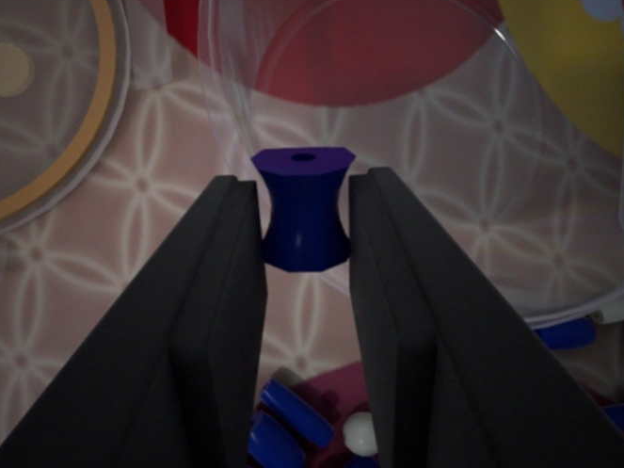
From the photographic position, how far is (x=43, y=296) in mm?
167

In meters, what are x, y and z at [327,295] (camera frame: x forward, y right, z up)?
(0.181, 0.006, -0.025)

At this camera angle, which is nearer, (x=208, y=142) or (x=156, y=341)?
(x=156, y=341)

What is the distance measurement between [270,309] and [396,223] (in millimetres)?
134

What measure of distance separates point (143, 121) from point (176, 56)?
0.100 feet

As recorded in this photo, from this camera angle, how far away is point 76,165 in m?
0.168

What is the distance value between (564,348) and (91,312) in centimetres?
19.0

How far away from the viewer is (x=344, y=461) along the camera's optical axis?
0.178m

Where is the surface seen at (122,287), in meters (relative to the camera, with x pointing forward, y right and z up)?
(0.171, -0.075, -0.021)

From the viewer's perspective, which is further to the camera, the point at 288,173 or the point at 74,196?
the point at 74,196

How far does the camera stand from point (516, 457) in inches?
0.92

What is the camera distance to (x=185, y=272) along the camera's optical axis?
0.042 meters

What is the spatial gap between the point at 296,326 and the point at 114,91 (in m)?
0.120

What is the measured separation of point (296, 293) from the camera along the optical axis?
0.588 ft

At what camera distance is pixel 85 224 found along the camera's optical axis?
170mm

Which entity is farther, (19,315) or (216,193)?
(19,315)

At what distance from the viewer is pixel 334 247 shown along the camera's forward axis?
67 millimetres
